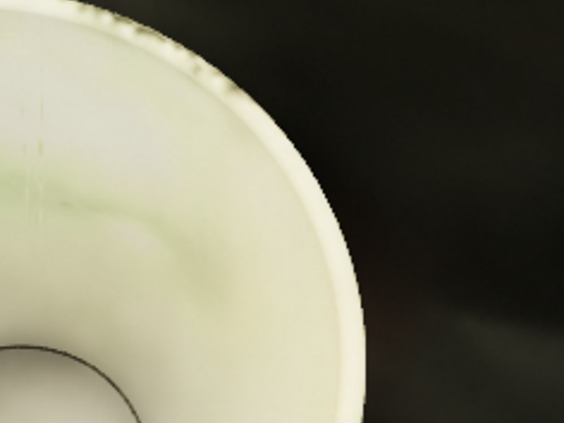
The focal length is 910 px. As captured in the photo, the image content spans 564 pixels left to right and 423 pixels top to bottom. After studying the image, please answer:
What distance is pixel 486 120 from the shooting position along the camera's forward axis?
0.133 m

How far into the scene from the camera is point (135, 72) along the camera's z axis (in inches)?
4.71

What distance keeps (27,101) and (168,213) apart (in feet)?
0.089

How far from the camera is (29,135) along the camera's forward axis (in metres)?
0.135

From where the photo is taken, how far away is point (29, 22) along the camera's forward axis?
0.379 ft

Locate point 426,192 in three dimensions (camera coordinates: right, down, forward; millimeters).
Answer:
(23, -3, 148)

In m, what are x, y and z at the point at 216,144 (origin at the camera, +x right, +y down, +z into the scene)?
(-0.009, -0.009, 0.121)

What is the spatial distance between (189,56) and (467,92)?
40mm

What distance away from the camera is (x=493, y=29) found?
12.2 cm

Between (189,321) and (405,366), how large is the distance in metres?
0.055

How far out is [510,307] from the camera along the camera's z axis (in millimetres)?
160

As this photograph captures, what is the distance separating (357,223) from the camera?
0.161m

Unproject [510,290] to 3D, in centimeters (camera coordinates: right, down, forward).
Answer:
(3.9, 1.4, 15.7)

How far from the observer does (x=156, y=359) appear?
0.176 meters

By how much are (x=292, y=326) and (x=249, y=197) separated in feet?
0.059

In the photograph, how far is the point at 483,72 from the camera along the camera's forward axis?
0.127m
